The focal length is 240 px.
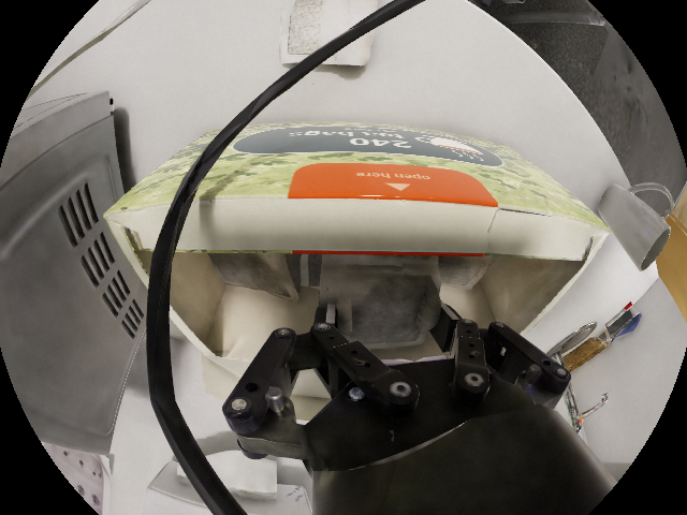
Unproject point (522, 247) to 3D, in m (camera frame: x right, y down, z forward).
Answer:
(0.073, -0.004, 0.082)

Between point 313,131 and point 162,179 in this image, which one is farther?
point 313,131

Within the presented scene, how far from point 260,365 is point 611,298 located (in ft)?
2.675

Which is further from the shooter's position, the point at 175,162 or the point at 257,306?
the point at 257,306

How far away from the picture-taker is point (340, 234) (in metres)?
0.077

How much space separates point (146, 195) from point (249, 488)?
37.7 centimetres

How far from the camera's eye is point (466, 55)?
11.7 centimetres

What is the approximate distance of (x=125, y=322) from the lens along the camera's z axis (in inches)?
7.39

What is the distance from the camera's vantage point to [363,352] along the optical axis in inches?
3.44

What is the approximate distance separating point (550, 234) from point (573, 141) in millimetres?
190

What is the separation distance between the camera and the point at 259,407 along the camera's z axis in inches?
2.50

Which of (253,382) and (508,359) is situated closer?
(253,382)

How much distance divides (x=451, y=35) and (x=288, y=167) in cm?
15.6

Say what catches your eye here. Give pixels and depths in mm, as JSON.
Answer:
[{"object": "mug", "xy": [614, 201], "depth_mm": 159}]

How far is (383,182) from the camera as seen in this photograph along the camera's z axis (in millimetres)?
76

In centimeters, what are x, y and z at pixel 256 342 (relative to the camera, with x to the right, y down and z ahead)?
(-6.8, 6.6, 17.3)

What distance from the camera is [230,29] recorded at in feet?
0.339

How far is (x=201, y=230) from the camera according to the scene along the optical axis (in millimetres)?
76
